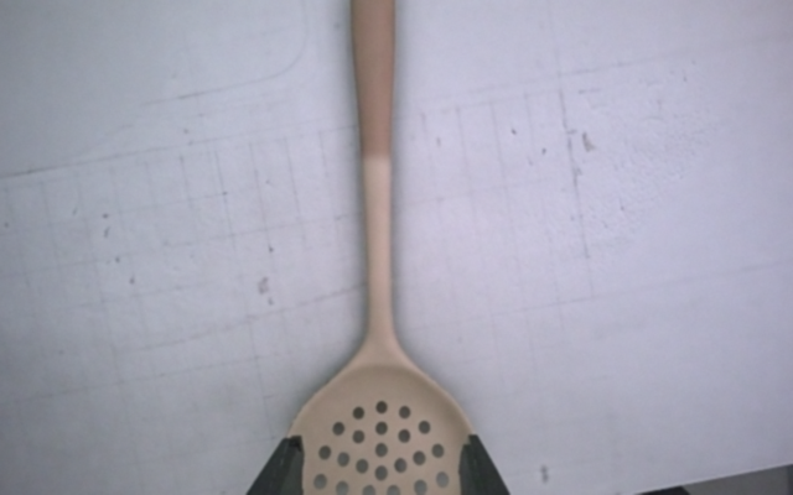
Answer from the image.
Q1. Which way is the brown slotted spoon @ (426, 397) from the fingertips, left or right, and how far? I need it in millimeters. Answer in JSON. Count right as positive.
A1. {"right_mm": 21}

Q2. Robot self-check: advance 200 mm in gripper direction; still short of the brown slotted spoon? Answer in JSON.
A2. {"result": false}

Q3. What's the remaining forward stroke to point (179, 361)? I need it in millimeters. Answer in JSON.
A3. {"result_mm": 85}

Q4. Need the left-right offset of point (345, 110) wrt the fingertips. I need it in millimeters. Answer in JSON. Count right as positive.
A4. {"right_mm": -24}

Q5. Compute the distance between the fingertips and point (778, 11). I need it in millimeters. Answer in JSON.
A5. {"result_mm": 310}

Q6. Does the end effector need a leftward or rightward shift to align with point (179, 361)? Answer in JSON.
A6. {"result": "left"}

